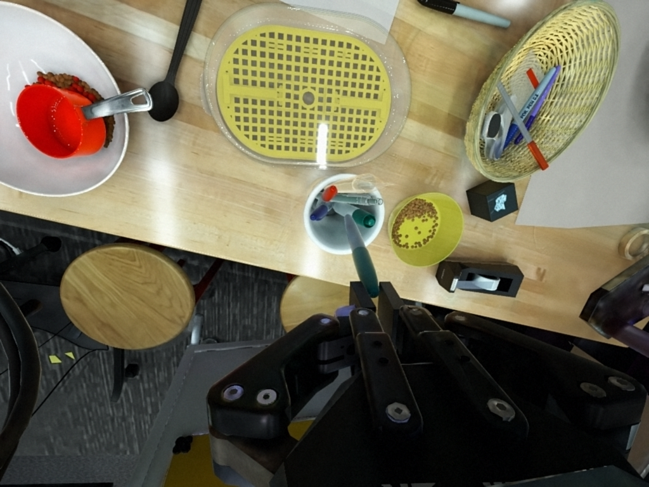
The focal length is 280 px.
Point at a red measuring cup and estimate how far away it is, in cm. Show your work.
Location: (52, 111)
Opposite edges: (83, 155), (85, 97)
Span in pixels = sqrt((85 - 83)^2 + (155 - 97)^2) = 58 px
Actual span ≈ 6.4 cm
Depth = focal length * actual span / span in pixels = 280 * 6.4 / 58 = 30.9 cm
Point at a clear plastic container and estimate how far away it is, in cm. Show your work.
Location: (339, 115)
Opposite edges: (201, 73), (410, 104)
Span in pixels = sqrt((410 - 201)^2 + (104 - 73)^2) = 211 px
Actual span ≈ 24.0 cm
Depth = focal length * actual span / span in pixels = 280 * 24.0 / 211 = 31.8 cm
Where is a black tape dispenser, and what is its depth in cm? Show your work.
Location: (461, 274)
Opposite edges: (478, 292), (480, 260)
Span in pixels = sqrt((480 - 478)^2 + (292 - 260)^2) = 32 px
Actual span ≈ 5.9 cm
Depth = focal length * actual span / span in pixels = 280 * 5.9 / 32 = 51.6 cm
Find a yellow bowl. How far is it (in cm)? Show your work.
Location: (436, 246)
Opposite edges: (389, 239), (463, 220)
Span in pixels = sqrt((463 - 389)^2 + (239 - 220)^2) = 76 px
Actual span ≈ 12.3 cm
Depth = focal length * actual span / span in pixels = 280 * 12.3 / 76 = 45.3 cm
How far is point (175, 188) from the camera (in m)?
0.39
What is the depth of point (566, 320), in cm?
61.0
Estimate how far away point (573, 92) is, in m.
0.40
